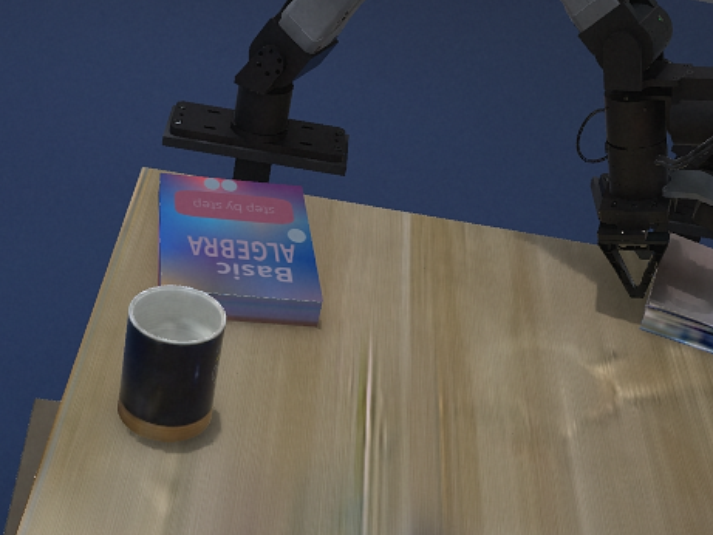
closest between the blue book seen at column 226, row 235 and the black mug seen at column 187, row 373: The black mug
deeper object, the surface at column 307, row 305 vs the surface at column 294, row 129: The surface at column 294, row 129
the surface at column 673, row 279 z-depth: 1.38 m
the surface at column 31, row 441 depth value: 1.44 m
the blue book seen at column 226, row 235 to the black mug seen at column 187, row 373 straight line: 0.28 m
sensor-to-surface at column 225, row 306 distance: 1.22 m
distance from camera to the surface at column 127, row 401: 1.07 m
